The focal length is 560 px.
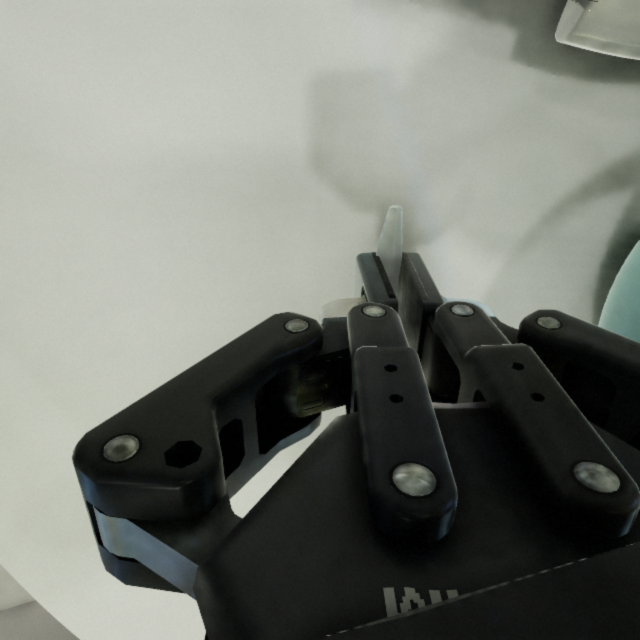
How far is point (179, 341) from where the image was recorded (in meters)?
0.217

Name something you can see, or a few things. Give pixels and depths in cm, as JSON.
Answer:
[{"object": "white plastic spoon", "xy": [384, 251], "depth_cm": 16.1}]

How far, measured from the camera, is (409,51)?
0.171m

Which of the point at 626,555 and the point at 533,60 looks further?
the point at 533,60

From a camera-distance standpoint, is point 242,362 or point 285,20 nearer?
point 242,362

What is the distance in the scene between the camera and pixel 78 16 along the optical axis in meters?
0.163

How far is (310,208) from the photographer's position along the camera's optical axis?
0.193 m

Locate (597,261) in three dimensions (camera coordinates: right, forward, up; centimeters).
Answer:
(10.4, 20.8, 2.2)

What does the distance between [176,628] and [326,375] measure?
248 millimetres

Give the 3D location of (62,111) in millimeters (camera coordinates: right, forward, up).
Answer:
(-81, 175, 66)

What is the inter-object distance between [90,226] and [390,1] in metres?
0.121

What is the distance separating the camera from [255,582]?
6.9 cm

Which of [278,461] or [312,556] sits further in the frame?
[278,461]

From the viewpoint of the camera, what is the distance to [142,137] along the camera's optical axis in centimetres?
18.0

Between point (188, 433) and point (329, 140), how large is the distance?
0.404 ft

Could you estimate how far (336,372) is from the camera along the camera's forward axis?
126 millimetres

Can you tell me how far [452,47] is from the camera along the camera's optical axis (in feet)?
0.562
